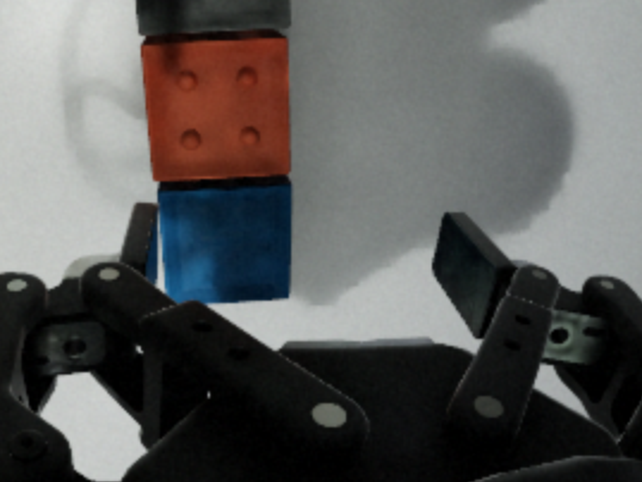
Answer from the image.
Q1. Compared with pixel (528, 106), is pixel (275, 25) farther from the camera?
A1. No

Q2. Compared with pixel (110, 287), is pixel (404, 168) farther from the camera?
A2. Yes

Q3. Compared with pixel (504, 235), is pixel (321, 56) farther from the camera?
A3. No

